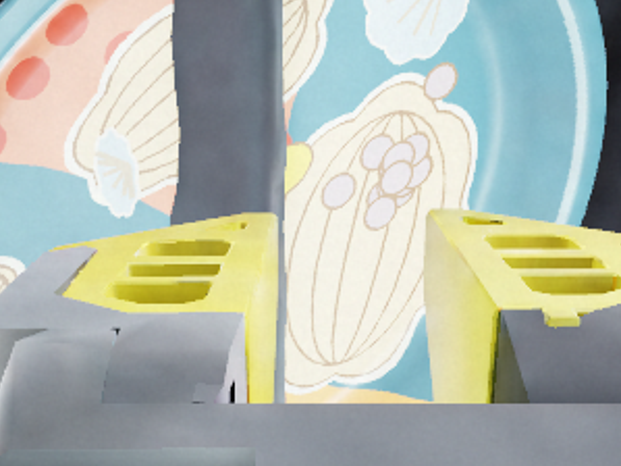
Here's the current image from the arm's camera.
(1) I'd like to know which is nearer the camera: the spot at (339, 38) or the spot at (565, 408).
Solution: spot at (565, 408)
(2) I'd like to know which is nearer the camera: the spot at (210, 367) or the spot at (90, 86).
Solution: spot at (210, 367)
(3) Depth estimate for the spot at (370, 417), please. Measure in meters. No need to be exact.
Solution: 0.12
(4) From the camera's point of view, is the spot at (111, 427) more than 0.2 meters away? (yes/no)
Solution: no
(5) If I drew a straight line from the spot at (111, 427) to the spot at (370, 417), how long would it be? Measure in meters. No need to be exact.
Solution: 0.02
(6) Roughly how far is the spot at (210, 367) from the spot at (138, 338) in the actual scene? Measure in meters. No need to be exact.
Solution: 0.01
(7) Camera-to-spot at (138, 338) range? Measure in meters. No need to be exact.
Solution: 0.13
